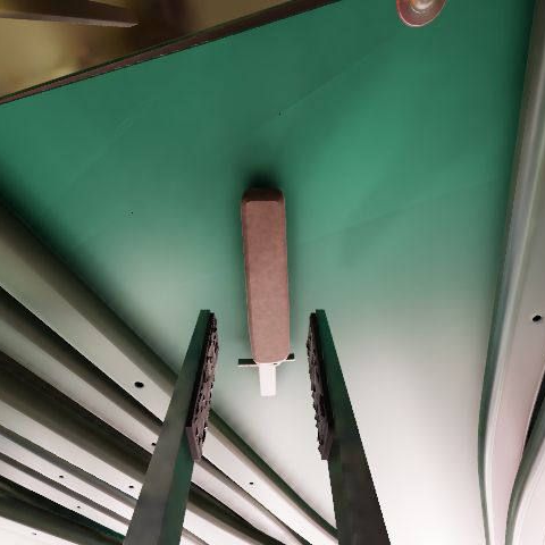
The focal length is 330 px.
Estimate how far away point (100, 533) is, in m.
0.325
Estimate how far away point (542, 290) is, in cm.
15.0
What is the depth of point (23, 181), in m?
0.139
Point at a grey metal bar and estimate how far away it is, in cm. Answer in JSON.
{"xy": [5, 240], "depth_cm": 13.7}
